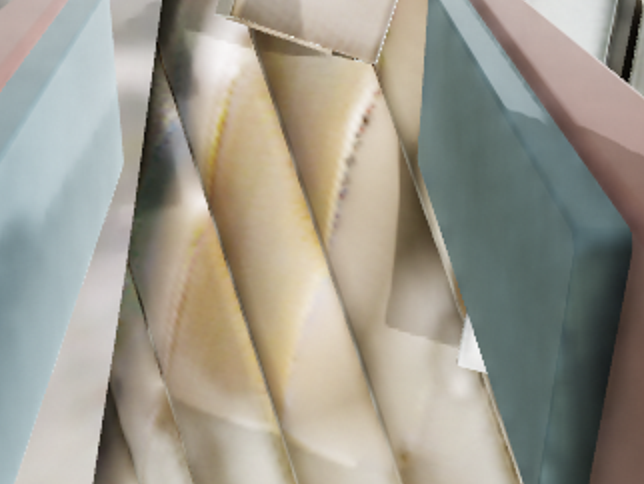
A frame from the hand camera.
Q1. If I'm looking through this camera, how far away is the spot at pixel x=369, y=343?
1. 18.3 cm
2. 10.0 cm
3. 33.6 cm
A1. 1

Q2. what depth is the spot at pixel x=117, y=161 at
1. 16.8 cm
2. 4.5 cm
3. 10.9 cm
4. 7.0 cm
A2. 3

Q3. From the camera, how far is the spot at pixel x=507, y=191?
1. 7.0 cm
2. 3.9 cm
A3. 1

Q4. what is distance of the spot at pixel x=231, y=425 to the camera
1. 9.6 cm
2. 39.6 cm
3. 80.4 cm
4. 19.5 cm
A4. 4

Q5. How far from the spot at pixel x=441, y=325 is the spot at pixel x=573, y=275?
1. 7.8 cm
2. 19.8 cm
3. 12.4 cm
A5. 3

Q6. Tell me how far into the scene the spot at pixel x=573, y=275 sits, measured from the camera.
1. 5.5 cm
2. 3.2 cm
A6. 1

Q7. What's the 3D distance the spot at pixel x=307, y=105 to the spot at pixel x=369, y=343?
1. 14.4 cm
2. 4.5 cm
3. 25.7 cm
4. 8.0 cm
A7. 2

